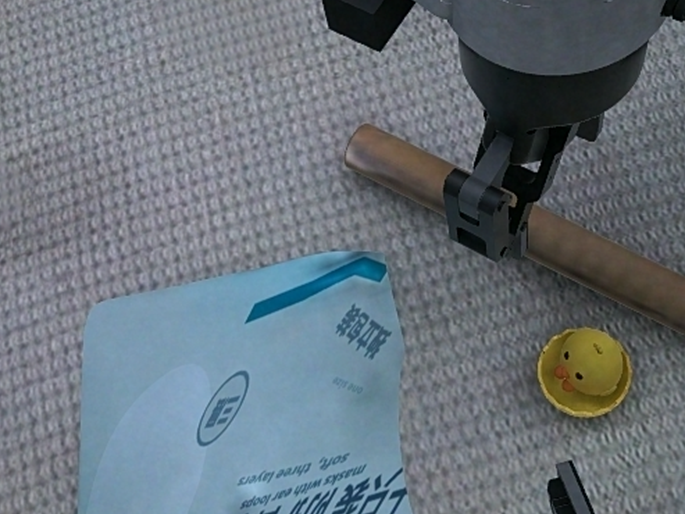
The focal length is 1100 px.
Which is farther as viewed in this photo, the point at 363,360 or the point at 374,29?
the point at 363,360

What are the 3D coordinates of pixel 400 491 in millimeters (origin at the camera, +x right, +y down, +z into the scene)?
(31, 123, 577)

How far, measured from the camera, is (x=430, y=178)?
0.619m

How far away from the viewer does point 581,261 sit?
0.589 meters

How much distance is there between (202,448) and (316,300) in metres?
0.105

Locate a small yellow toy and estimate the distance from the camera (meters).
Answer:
(596, 361), 0.555 meters

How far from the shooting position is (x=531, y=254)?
60.4cm

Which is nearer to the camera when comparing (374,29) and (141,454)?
(374,29)

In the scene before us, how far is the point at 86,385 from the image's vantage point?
24.57 inches

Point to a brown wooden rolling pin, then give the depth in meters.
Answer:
(681, 292), 0.572 meters

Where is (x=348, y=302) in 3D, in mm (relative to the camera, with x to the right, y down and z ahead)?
(3, 25, 621)

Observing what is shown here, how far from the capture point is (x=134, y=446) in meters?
0.594

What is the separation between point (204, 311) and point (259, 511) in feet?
0.397

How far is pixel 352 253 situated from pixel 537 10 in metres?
0.287

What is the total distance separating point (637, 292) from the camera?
0.579 m

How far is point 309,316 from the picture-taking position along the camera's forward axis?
0.618m

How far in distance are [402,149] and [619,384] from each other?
0.176m

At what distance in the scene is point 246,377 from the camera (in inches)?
23.70

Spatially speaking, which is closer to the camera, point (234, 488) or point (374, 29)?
point (374, 29)
